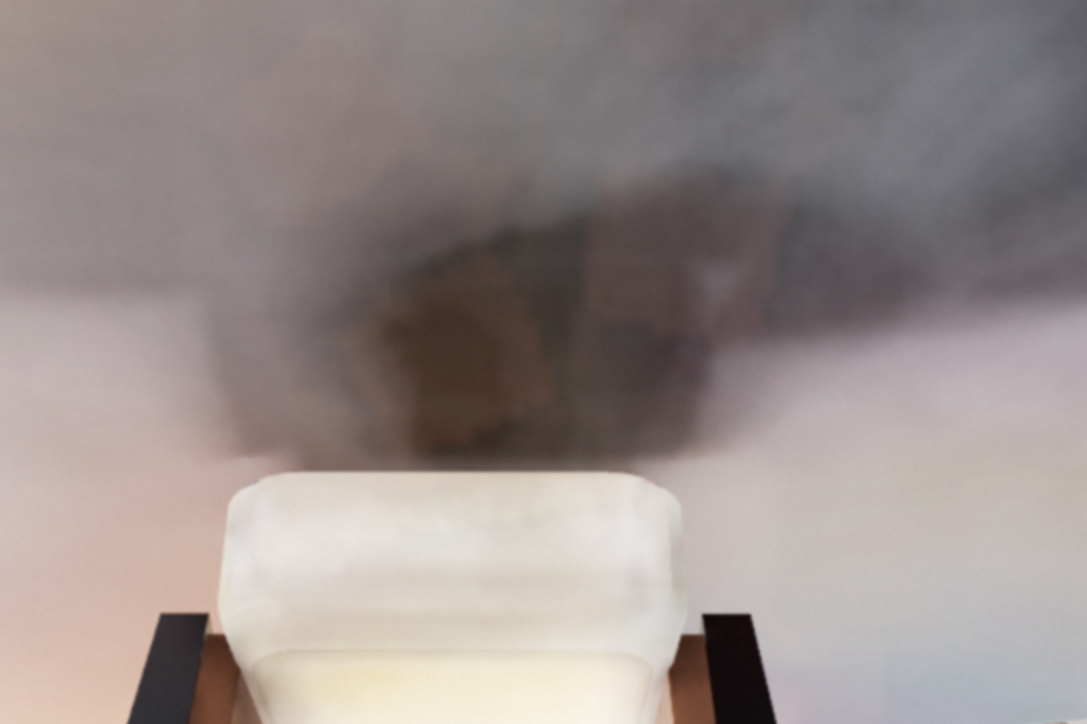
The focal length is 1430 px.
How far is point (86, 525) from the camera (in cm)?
14.3
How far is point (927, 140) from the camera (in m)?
0.097
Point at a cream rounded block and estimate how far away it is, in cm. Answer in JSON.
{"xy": [492, 616], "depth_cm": 9.8}
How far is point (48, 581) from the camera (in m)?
0.154
